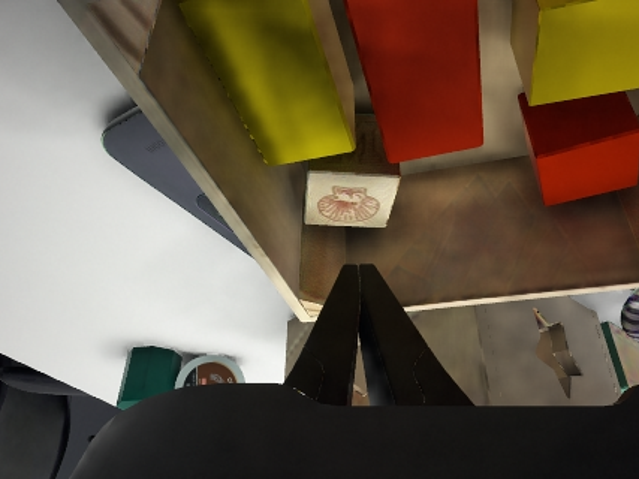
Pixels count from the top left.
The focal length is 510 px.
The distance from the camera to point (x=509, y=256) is 7 inches.
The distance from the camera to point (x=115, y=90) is 7 inches.
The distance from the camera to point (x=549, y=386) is 9 inches.
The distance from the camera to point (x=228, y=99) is 5 inches.
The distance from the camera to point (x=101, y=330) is 14 inches.
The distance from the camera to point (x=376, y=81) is 5 inches.
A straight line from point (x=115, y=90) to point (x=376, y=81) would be 4 inches long.
